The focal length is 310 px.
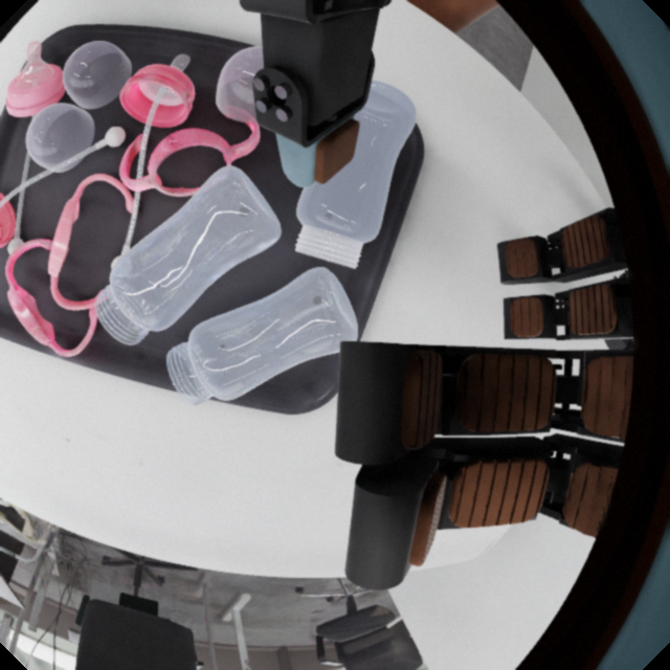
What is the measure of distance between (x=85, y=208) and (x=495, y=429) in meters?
0.31

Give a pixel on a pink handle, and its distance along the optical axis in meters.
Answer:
(166, 144), 0.159 meters

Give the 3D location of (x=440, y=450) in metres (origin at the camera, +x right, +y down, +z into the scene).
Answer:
(0.024, 0.027, 0.066)

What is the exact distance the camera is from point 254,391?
0.923ft

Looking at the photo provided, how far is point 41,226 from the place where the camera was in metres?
0.18

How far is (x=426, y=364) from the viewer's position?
5.2 centimetres

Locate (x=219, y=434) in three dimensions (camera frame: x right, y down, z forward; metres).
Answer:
(-0.119, 0.103, 0.297)

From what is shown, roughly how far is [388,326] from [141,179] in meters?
0.26

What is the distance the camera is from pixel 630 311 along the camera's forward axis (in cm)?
7.4

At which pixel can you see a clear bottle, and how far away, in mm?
[263, 327], 214 mm

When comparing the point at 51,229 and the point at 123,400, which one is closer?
the point at 51,229

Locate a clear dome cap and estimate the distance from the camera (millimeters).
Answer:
(99, 75), 132 millimeters

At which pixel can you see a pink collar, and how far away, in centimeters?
(147, 95), 16.8 centimeters

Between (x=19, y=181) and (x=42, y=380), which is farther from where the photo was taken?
(x=42, y=380)

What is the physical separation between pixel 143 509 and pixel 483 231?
1.722 ft

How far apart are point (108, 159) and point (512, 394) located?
30.8cm

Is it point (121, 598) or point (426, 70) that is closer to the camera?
point (426, 70)

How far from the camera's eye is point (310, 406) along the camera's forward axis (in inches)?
11.54

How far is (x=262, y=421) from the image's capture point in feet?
1.00

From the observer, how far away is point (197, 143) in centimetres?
16.5

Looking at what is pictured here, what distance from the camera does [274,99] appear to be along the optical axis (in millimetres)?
62
